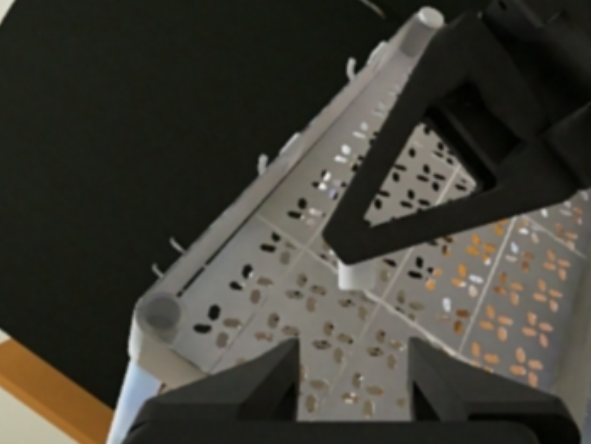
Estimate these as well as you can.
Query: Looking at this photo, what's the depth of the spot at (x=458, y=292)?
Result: roughly 33.6 centimeters
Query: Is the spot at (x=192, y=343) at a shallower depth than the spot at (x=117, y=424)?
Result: yes
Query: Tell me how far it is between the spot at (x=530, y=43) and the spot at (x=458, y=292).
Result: roughly 17.4 centimeters
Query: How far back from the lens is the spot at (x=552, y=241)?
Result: roughly 38.4 centimeters
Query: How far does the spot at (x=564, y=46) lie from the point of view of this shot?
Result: roughly 17.6 centimeters
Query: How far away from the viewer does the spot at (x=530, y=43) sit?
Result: roughly 19.4 centimeters
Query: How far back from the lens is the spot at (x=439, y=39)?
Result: roughly 18.4 centimeters
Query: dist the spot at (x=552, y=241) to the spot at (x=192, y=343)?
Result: roughly 24.2 centimeters
